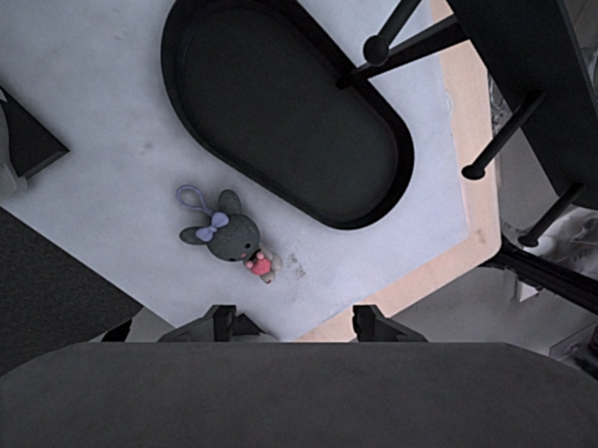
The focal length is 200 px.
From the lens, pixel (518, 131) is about 104 centimeters away.
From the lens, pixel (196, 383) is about 6 centimeters away.
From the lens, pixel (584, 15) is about 88 centimeters away.
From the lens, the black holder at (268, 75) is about 21 centimeters away.
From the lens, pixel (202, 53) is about 19 centimeters away.
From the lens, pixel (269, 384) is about 6 centimeters away.
